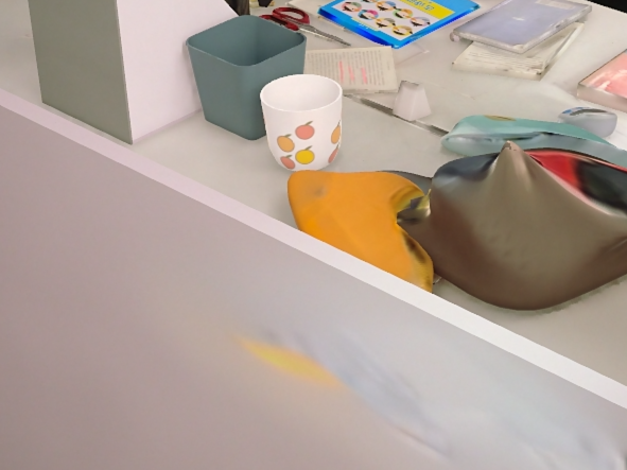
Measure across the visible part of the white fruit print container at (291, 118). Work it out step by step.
Physical size ≈ 10.7 cm
Opposite edges: (265, 122), (341, 122)
Apparent size = 341 - 265 = 76 px
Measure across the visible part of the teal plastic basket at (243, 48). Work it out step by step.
Physical size ≈ 17.6 cm
Opposite edges: (213, 124), (262, 18)
Apparent size = sqrt((262 - 213)^2 + (124 - 18)^2) = 117 px
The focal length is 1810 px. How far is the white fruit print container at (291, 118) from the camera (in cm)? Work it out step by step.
Depth = focal length * physical size / apparent size = 1810 * 10.7 / 76 = 254.8 cm
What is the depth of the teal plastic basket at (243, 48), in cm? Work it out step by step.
Depth = focal length * physical size / apparent size = 1810 * 17.6 / 117 = 272.3 cm
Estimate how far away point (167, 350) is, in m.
2.331
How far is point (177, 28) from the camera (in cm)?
264.6
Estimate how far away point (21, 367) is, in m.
2.627
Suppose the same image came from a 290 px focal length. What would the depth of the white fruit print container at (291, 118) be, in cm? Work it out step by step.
Depth = focal length * physical size / apparent size = 290 * 10.7 / 76 = 40.8 cm
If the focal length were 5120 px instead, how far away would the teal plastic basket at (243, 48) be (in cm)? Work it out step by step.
Depth = focal length * physical size / apparent size = 5120 * 17.6 / 117 = 770.2 cm
